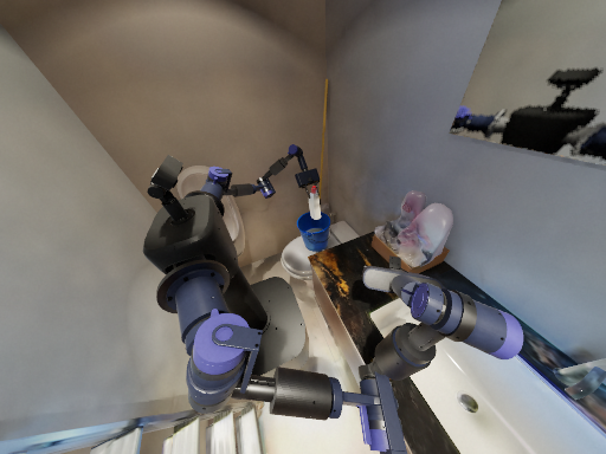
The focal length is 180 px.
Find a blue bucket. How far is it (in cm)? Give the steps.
Location: (316, 237)
Edges: (300, 231), (328, 231)
Apparent size = 328 - 300 = 28 px
Real size: about 21.4 cm
Distance from the camera = focal length * real size / apparent size = 180 * 21.4 / 28 = 137.6 cm
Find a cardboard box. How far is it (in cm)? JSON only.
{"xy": [436, 261], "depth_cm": 79.9}
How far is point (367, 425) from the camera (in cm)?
38.5
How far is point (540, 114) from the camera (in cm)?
44.3
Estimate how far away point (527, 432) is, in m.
0.520
